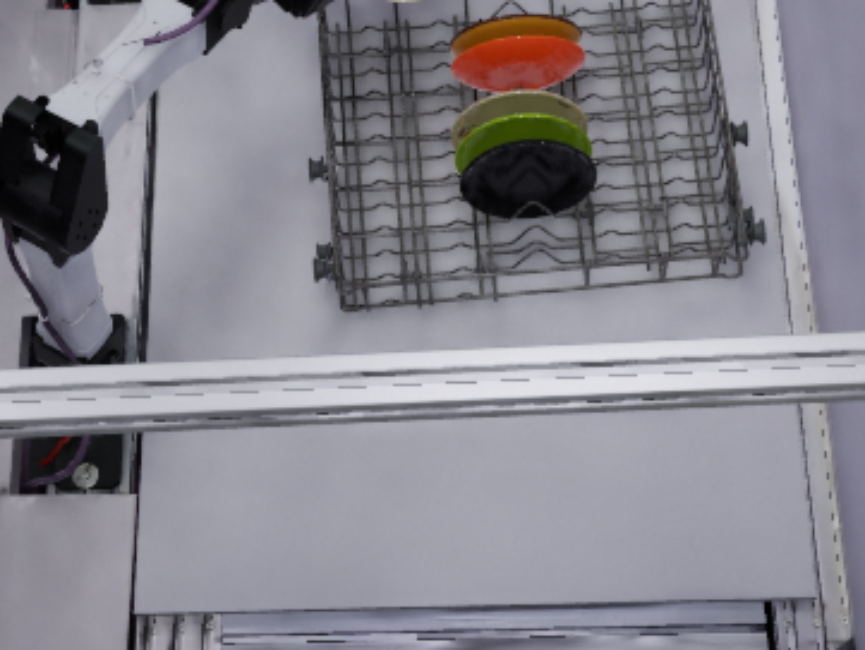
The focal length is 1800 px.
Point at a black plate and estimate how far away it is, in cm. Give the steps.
Pixel: (521, 173)
Opposite edges: (460, 178), (596, 178)
Span in pixels = 596 - 460 = 136 px
True span ≈ 15.1 cm
Depth = focal length · true span / span in pixels = 1800 · 15.1 / 136 = 199.9 cm
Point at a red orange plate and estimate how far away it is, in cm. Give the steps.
Pixel: (518, 63)
Opposite edges: (450, 68), (584, 59)
Span in pixels = √((584 - 450)² + (68 - 59)²) = 134 px
True span ≈ 15.0 cm
Depth = focal length · true span / span in pixels = 1800 · 15.0 / 134 = 201.5 cm
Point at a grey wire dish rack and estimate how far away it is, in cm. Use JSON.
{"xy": [727, 142], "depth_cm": 196.3}
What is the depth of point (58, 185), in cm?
159.0
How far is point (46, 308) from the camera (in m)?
1.75
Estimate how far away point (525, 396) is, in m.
0.95
